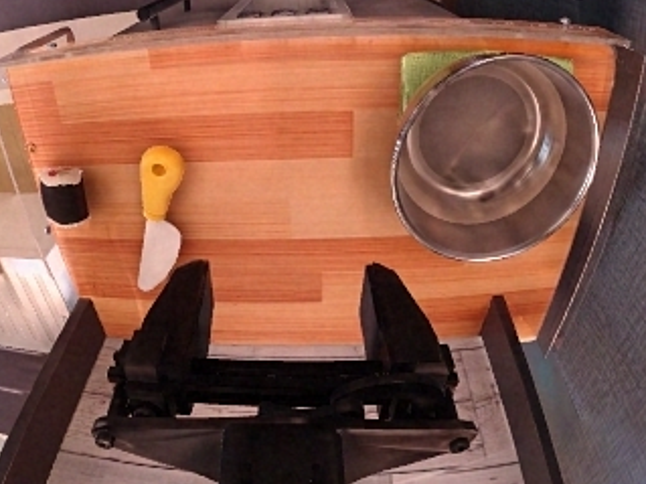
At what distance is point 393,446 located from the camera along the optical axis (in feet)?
0.373

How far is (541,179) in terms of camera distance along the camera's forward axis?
0.266 metres

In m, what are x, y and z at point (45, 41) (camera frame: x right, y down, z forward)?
(-0.287, -0.200, 0.391)

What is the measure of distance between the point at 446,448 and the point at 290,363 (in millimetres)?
49

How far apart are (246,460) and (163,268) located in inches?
9.87

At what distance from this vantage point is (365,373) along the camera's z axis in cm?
13.1

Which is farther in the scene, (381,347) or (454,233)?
(454,233)

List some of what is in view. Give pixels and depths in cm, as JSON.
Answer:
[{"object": "toy knife", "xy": [154, 163], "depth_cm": 26.0}, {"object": "silver metal container", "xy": [456, 158], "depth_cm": 27.3}]

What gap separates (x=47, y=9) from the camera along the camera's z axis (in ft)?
2.161

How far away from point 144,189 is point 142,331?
174 mm

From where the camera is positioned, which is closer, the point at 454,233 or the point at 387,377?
the point at 387,377

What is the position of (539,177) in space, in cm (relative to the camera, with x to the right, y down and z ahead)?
(13.5, -3.6, 26.8)

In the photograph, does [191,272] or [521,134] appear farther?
[521,134]

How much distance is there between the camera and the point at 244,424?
0.105m

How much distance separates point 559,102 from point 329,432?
8.68 inches

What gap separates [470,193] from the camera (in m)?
0.286

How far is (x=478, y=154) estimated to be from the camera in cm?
27.2

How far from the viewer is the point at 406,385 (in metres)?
0.113
